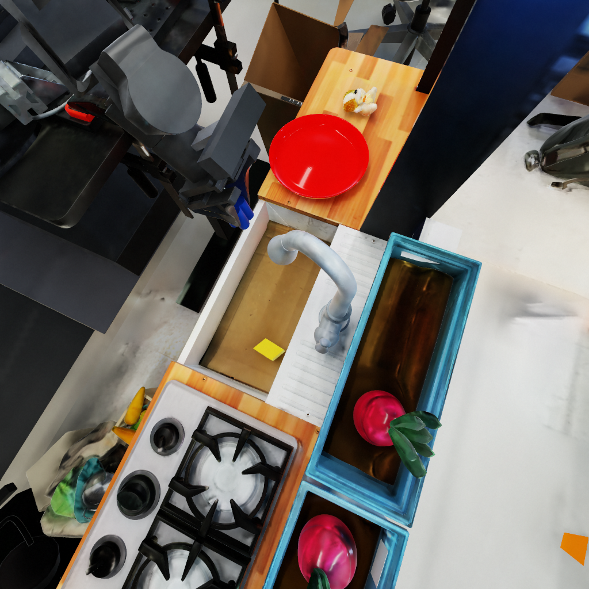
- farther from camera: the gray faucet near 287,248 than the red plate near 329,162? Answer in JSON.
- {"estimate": false}
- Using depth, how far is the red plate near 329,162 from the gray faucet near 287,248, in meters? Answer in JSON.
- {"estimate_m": 0.314}
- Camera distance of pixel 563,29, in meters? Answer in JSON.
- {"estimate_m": 0.181}
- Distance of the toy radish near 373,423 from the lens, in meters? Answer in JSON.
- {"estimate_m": 0.272}
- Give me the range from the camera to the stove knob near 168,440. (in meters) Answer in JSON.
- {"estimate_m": 0.397}
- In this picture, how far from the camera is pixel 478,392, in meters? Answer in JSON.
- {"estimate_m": 0.968}
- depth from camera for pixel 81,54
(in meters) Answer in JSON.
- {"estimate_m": 0.245}
